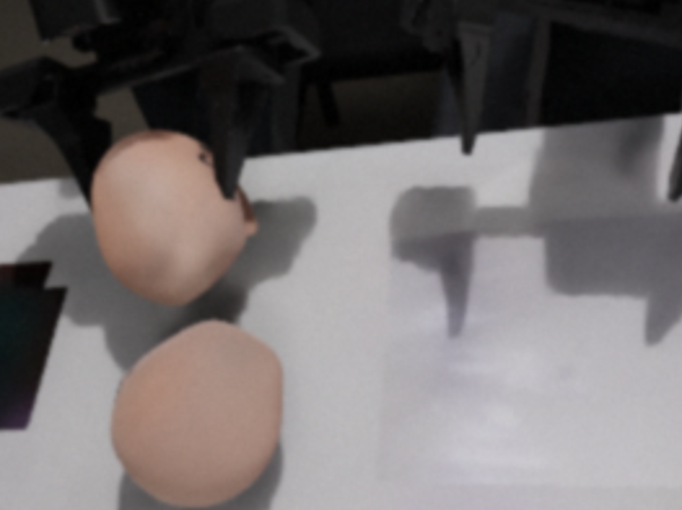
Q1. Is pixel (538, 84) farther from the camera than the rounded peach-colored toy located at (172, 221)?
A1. yes

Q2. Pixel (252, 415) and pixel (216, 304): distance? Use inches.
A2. 5.2 in

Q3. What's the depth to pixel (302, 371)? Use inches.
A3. 19.2 in

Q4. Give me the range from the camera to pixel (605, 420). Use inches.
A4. 17.4 in

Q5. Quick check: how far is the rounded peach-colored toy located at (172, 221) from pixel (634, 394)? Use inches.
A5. 9.3 in

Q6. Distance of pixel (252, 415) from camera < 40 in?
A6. yes

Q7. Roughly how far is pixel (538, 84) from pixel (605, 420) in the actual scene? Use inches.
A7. 23.1 in

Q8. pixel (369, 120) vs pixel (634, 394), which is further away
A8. pixel (369, 120)

